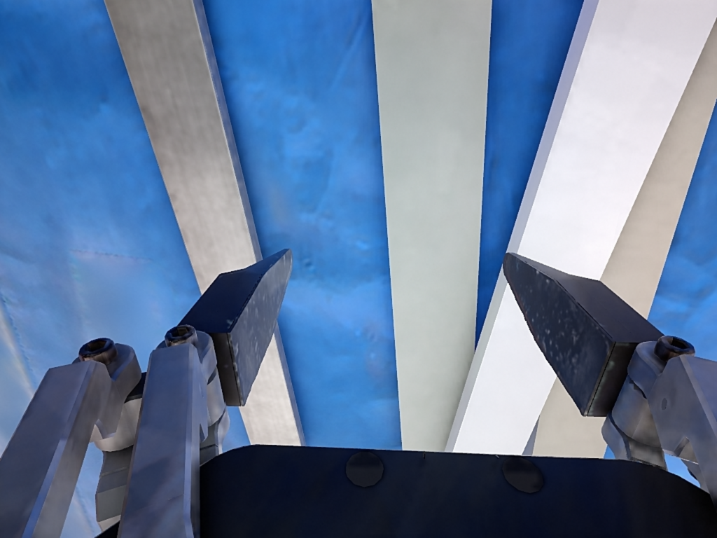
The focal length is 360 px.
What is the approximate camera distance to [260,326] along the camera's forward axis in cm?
9.4

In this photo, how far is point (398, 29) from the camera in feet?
0.490

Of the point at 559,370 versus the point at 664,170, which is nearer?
the point at 559,370

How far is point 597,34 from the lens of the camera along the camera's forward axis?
0.135 meters

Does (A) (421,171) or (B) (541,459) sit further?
(A) (421,171)

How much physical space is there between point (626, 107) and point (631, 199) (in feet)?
0.134

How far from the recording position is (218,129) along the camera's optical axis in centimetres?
17.2

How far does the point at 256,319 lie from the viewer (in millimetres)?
90

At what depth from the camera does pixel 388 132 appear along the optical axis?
16.7 centimetres

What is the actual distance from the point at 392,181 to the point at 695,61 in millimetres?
125

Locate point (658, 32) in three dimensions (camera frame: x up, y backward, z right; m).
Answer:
(0.088, -0.135, 0.111)

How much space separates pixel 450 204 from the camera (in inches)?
7.09

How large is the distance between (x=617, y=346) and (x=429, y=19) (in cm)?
14.0

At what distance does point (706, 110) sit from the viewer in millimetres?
158

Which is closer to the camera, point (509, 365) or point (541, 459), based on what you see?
point (541, 459)

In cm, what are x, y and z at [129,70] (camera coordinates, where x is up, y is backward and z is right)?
(8.8, -16.2, -10.2)

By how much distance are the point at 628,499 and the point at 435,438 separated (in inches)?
9.11
